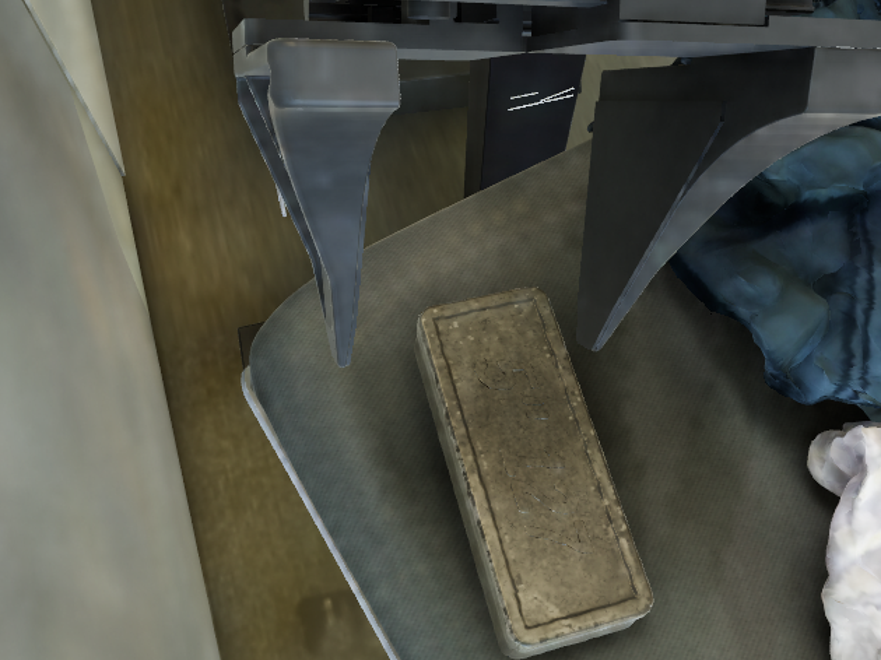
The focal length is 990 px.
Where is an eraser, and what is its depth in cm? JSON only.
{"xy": [558, 558], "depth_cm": 33.1}
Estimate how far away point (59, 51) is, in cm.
103.3
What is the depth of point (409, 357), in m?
0.385
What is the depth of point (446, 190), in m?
1.268
